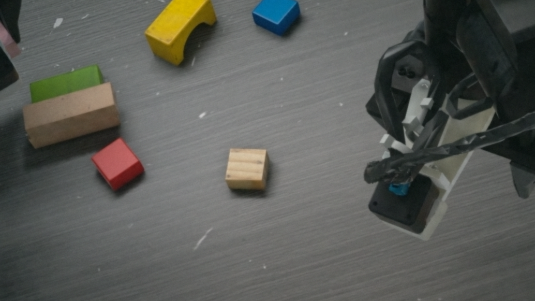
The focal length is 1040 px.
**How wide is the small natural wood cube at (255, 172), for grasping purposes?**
0.032 meters

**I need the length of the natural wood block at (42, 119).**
0.077 meters

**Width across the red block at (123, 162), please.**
0.030 meters

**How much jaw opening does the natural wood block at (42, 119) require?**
0.028 meters

